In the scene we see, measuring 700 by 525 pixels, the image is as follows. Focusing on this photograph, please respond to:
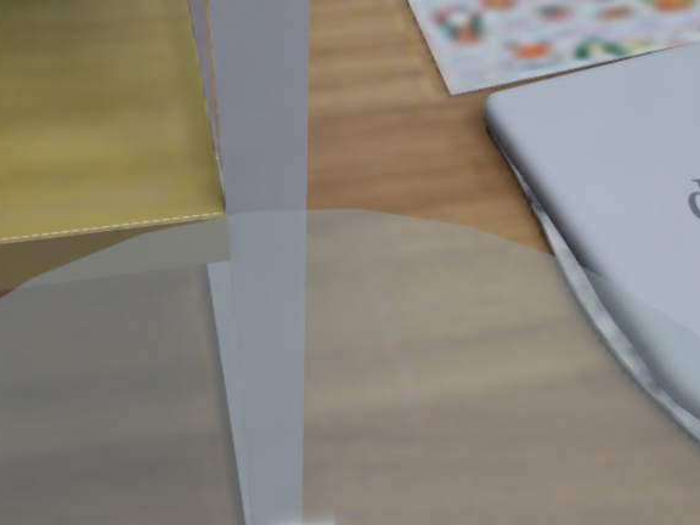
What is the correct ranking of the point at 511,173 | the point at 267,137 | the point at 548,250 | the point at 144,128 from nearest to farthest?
the point at 267,137
the point at 144,128
the point at 548,250
the point at 511,173

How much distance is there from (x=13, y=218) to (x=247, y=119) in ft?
0.128

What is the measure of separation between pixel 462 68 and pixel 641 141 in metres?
0.103

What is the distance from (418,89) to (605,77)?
92 mm

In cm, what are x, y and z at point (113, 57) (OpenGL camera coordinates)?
(-4.3, 3.7, -15.4)

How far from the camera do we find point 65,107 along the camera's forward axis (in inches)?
5.64

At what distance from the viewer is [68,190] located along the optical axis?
0.130m

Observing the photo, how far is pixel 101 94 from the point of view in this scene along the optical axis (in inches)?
5.76

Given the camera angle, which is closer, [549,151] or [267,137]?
[267,137]

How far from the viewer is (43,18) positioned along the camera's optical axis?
0.529 ft

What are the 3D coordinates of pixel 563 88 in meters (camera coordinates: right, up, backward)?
(0.104, 0.085, -0.418)

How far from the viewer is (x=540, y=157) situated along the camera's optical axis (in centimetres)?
38.2

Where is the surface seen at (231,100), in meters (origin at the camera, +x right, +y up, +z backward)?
(-0.016, 0.022, -0.114)

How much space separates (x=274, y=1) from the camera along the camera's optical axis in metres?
0.104

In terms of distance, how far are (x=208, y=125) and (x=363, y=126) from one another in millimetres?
277

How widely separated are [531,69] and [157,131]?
343 mm

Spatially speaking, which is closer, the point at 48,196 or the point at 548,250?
the point at 48,196

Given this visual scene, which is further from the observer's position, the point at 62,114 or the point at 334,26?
the point at 334,26

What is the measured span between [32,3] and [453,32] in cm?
33.6

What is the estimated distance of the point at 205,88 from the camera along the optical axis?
359mm

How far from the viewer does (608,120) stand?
402 millimetres

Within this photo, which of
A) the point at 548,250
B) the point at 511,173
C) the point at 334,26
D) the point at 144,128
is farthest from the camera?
the point at 334,26

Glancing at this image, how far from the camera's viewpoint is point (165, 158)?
136 mm
